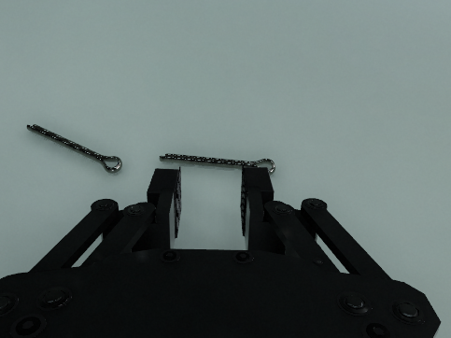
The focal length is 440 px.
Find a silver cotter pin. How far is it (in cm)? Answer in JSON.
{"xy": [218, 163], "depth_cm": 19.7}
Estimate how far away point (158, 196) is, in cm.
13.3
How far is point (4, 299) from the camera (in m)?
0.085
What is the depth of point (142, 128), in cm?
21.2
